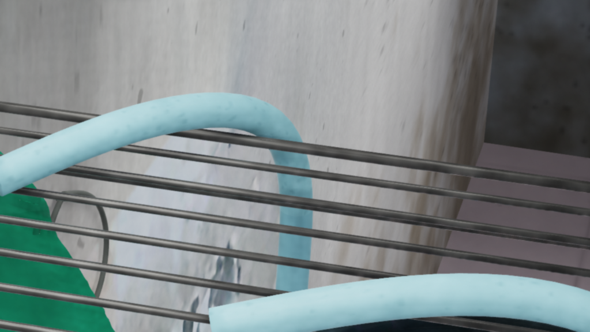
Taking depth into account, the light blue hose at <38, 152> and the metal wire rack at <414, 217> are 14.8 cm apart.
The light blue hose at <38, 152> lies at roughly 78.7 cm from the camera.
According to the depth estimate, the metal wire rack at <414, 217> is 79.5 cm from the camera.
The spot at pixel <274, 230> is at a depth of 78.3 cm.
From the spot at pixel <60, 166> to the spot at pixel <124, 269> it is 6.4 cm.
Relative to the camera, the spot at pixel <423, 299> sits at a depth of 69.0 cm.
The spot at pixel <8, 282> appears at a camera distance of 91.6 cm.
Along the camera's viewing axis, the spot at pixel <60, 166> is 79.2 cm out.
